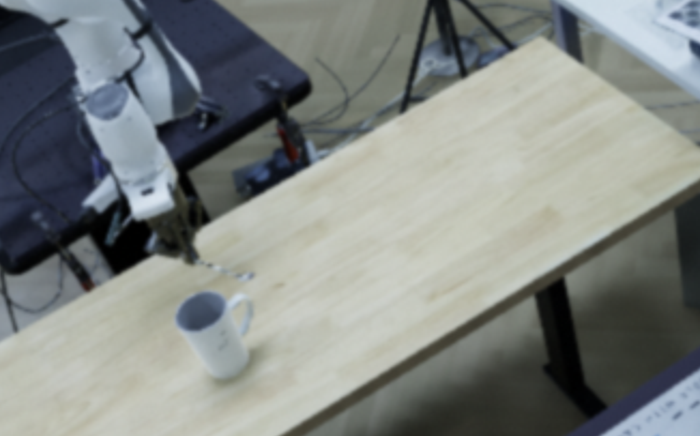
depth reading for the white mug located at x=196, y=314:
1.75 metres
farther from lens, point x=434, y=389 or point x=149, y=303:
point x=434, y=389
point x=54, y=327 depth:
1.96 metres
